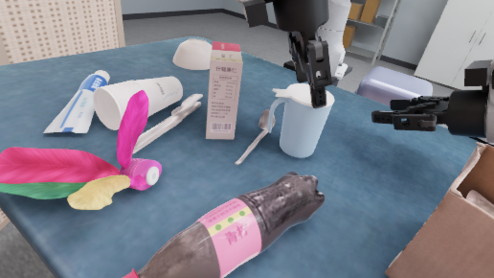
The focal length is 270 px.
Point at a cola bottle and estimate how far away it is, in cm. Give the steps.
Pixel: (213, 238)
Edges: (211, 210), (244, 261)
Apparent span = sqrt((244 - 211)^2 + (261 - 210)^2) = 61 px
Actual span: about 5.9 cm
Distance from the camera = focal length * actual span / apparent span = 270 * 5.9 / 61 = 26.1 cm
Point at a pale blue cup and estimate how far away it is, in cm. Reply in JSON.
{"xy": [300, 138], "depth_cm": 44.3}
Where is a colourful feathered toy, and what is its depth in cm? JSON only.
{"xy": [35, 176], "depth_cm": 25.3}
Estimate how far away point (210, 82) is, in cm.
42.1
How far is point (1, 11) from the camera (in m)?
0.814
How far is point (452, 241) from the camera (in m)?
0.237
